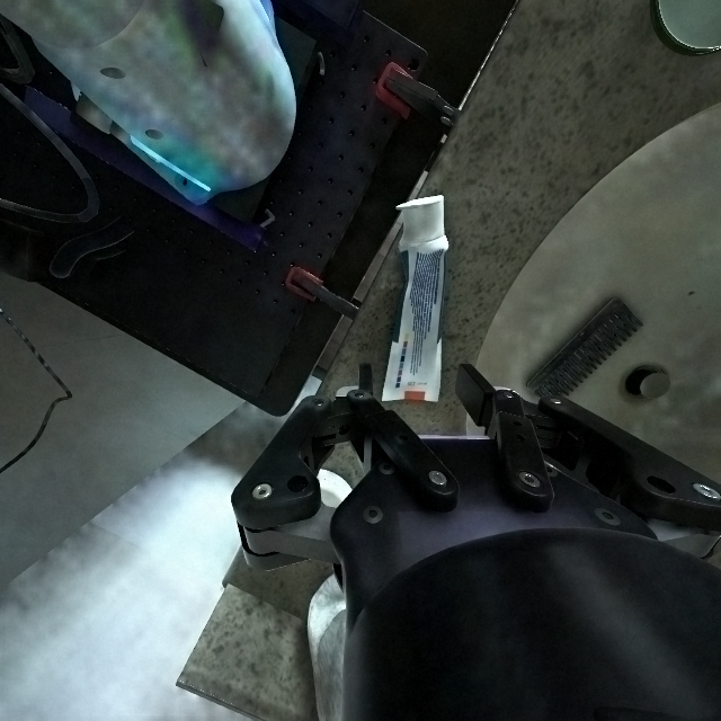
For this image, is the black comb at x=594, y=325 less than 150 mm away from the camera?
no
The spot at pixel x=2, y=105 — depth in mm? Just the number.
302
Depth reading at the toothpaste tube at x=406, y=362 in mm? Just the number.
226
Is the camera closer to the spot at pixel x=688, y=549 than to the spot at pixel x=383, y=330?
yes
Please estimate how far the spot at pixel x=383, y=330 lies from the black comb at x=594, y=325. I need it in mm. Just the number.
297
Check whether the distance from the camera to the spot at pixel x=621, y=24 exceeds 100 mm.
yes
